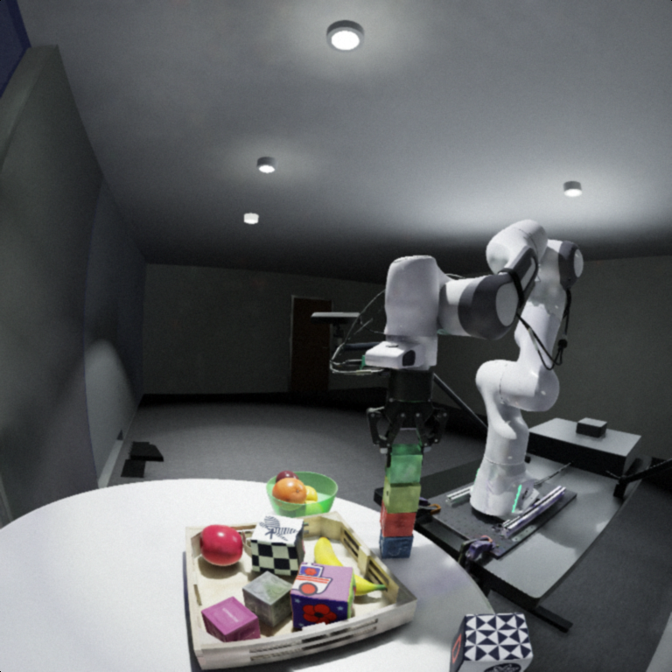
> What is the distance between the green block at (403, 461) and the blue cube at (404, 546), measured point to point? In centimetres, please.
17.5 centimeters
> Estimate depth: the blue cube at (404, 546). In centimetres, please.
50.2 centimeters
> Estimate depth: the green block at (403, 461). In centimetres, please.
50.8 centimeters
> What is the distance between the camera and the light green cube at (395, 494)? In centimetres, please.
50.2 centimeters
